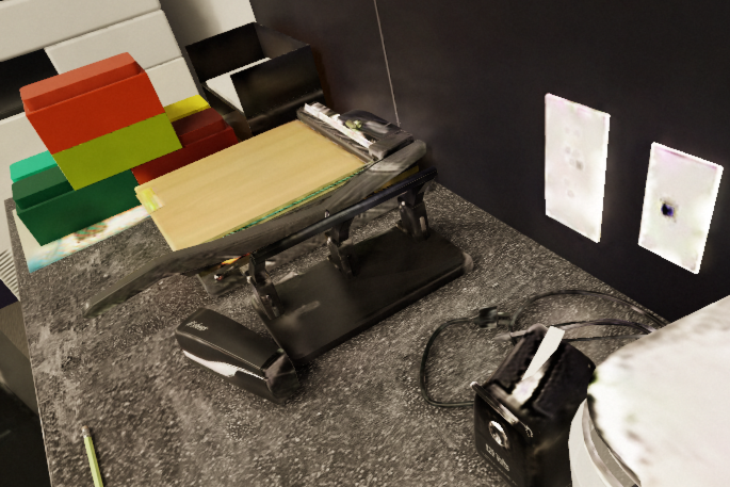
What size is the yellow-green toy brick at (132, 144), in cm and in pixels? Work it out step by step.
Physical span ≈ 18.9 cm
Edges: (63, 172), (173, 128)
Span in pixels = √((173 - 63)² + (172 - 128)²) = 118 px
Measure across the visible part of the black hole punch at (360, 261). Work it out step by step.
Physical span ≈ 24.7 cm
Edges: (260, 318), (428, 223)
Span in pixels = √((428 - 260)² + (318 - 223)²) = 193 px
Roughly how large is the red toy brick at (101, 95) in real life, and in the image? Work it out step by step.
Physical span ≈ 18.9 cm
Edges: (30, 123), (149, 78)
Span in pixels = √((149 - 30)² + (123 - 78)²) = 127 px
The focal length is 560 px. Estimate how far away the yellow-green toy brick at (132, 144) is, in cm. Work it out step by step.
Distance from the camera = focal length · physical span / span in pixels = 560 · 18.9 / 118 = 89.7 cm
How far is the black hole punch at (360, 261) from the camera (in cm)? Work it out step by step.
Distance from the camera = focal length · physical span / span in pixels = 560 · 24.7 / 193 = 71.7 cm
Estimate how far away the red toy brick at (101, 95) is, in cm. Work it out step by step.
Distance from the camera = focal length · physical span / span in pixels = 560 · 18.9 / 127 = 83.3 cm
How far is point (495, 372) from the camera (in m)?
0.47
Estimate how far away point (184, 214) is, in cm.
85.0
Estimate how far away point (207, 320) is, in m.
0.62
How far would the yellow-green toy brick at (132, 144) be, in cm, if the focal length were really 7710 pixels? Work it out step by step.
Distance from the camera = focal length · physical span / span in pixels = 7710 · 18.9 / 118 = 1234.9 cm
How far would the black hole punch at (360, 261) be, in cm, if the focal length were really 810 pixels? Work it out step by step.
Distance from the camera = focal length · physical span / span in pixels = 810 · 24.7 / 193 = 103.7 cm
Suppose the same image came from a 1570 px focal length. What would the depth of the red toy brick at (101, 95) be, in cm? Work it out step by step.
Distance from the camera = focal length · physical span / span in pixels = 1570 · 18.9 / 127 = 233.6 cm
